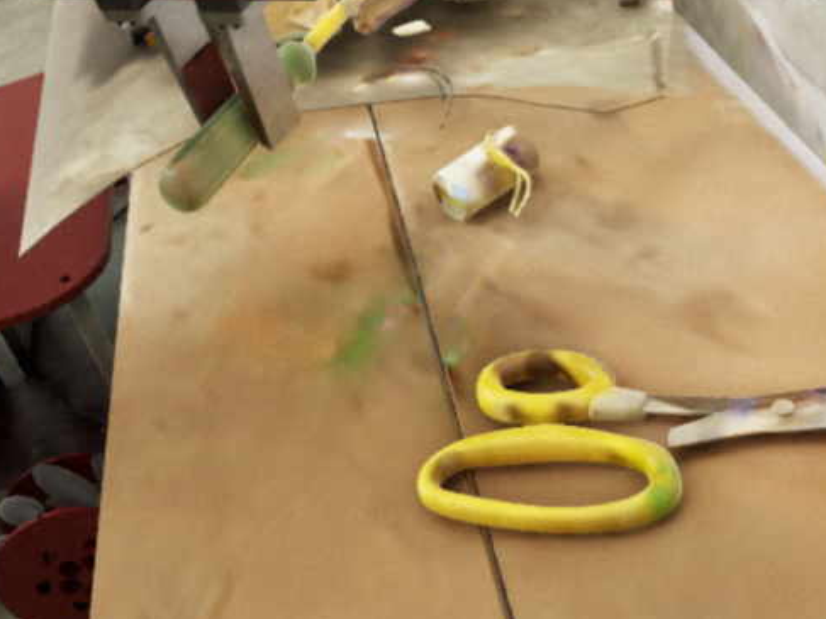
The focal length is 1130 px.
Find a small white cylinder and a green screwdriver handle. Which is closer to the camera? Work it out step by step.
Small white cylinder: pixel (472, 178), depth ≈ 56.9 cm
Green screwdriver handle: pixel (185, 192), depth ≈ 49.4 cm
Compare the depths: 49.4 < 56.9
Closer to the camera: green screwdriver handle
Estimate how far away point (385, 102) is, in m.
0.71
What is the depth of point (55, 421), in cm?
114.3
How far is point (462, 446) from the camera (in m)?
0.44
